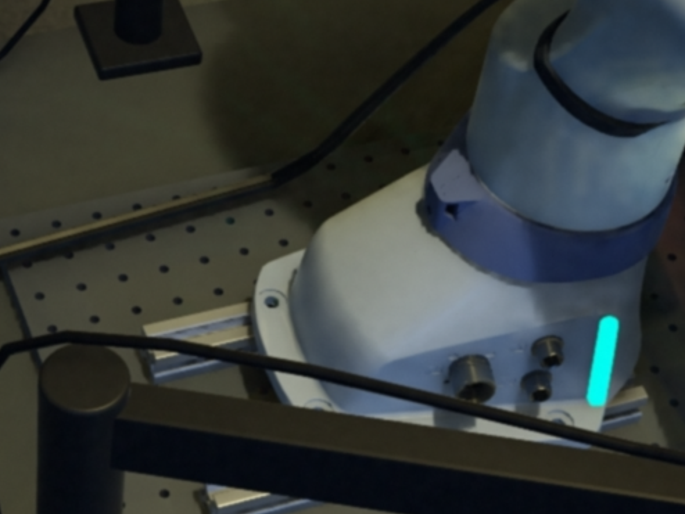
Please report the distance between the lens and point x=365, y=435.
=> Estimated at 0.74 metres.
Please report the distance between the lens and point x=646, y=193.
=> Estimated at 1.12 metres.
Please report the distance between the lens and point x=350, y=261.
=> Estimated at 1.18 metres.
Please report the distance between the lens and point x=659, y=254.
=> Estimated at 1.36 metres.
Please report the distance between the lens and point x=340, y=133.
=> Estimated at 1.27 metres.
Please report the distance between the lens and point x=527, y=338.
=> Estimated at 1.16 metres.
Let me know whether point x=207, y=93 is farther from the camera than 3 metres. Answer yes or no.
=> no
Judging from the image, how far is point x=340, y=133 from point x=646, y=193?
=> Close to 0.22 metres.
